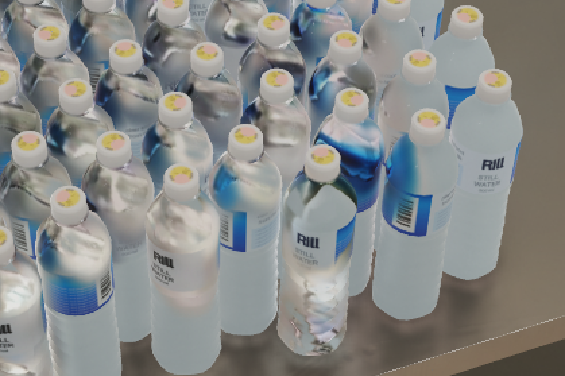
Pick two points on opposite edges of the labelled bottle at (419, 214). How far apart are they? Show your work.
Real size: about 6.0 cm
Edges: (381, 210), (451, 218)
Apparent size = sqrt((451 - 381)^2 + (218 - 210)^2) = 70 px
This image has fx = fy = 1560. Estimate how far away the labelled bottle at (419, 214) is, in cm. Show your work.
Depth = focal length * real size / apparent size = 1560 * 6.0 / 70 = 133.7 cm
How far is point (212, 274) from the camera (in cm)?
130.5
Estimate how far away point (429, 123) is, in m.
1.281
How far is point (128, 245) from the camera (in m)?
1.318
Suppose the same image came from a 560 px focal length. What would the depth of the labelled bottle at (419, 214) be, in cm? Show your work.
Depth = focal length * real size / apparent size = 560 * 6.0 / 70 = 48.0 cm
